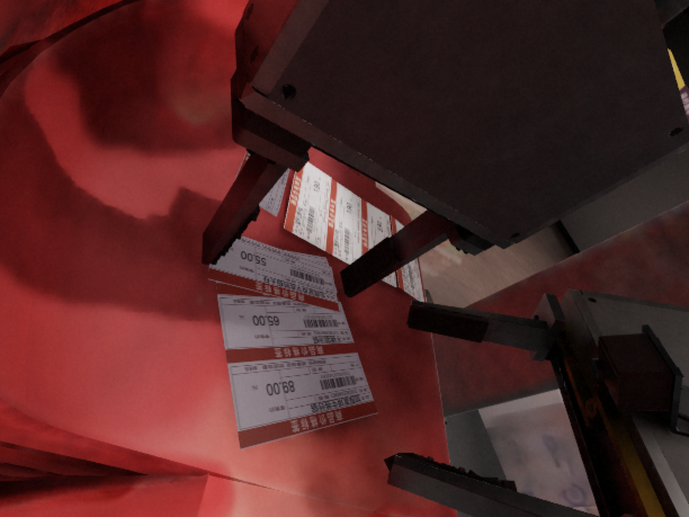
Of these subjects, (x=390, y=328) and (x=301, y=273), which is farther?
(x=390, y=328)

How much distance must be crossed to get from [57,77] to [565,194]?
0.225 meters

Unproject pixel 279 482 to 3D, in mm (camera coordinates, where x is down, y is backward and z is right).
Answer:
(101, -147, -30)

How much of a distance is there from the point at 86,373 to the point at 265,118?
0.111 meters

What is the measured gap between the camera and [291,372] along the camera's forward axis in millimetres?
180

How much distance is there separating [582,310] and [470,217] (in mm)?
109

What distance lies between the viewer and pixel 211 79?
25.4 cm

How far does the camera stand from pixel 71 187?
0.461ft

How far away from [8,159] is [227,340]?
0.362ft

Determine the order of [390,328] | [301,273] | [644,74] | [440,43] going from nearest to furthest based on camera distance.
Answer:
[440,43] < [644,74] < [301,273] < [390,328]

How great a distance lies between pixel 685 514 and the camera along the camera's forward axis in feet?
0.415

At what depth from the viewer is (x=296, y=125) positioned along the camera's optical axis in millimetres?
102

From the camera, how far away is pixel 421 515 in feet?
0.619

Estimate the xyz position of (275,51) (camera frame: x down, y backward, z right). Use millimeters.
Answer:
(-51, -83, -18)

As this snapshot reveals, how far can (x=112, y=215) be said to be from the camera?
155 mm

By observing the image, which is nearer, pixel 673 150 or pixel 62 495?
pixel 62 495

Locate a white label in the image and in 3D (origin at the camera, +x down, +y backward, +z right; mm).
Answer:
(296, 277), at (13, -220, -33)

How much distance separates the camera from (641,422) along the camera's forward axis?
0.507 ft
